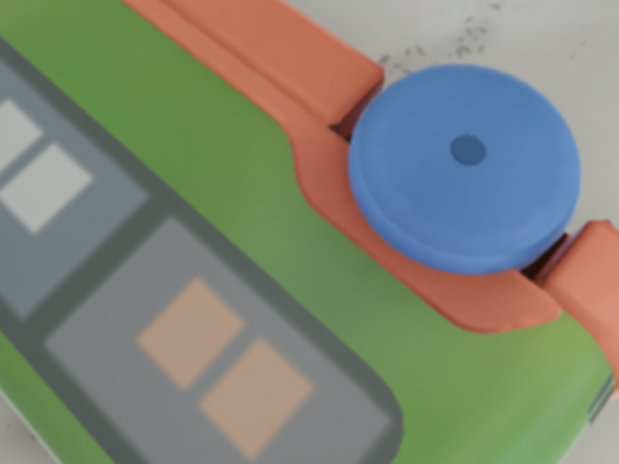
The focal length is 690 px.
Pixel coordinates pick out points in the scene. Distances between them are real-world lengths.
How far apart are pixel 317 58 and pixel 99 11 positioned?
2.9 centimetres

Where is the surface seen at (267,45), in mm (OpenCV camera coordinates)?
(-5, -22, 81)

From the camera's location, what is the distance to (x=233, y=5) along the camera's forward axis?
8.2cm

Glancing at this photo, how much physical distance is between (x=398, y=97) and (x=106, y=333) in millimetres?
39

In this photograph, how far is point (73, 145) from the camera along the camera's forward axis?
76 millimetres

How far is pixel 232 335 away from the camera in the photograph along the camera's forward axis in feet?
0.229

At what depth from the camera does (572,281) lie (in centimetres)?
7.3

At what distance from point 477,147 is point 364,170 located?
0.011 meters

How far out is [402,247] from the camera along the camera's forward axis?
7.2 centimetres

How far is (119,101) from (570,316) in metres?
0.053

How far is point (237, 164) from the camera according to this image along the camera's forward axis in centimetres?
7.6

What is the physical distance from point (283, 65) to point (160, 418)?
41mm

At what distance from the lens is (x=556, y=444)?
72 millimetres

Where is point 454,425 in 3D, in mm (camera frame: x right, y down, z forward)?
(13, 17, 68)

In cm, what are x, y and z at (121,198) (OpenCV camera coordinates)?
(-2.1, -0.4, 7.4)

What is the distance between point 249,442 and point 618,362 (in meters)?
0.037

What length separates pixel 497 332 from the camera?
71mm

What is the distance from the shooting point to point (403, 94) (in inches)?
2.92
